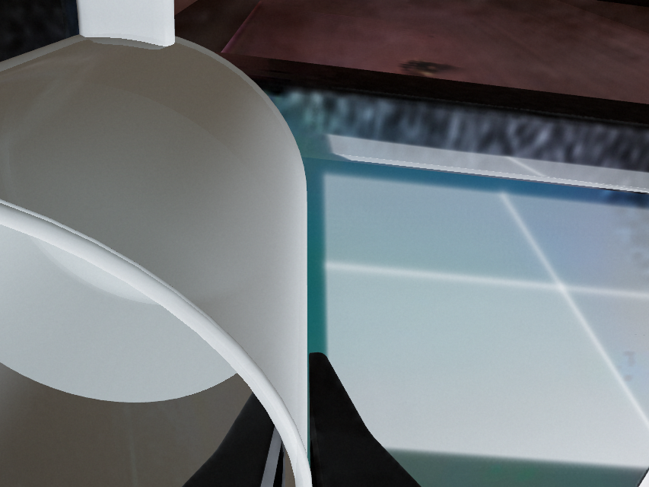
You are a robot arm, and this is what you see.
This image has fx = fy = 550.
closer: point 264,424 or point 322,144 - Point 264,424
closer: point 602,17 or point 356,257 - Point 356,257
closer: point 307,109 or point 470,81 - Point 307,109
